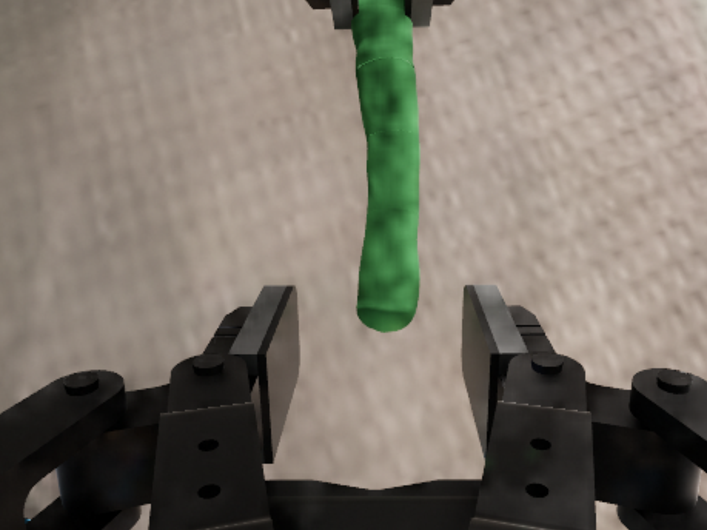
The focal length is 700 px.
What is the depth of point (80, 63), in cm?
24.6
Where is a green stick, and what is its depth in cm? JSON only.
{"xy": [388, 276], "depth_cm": 15.3}
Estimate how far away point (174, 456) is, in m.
0.081
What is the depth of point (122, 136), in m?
0.238
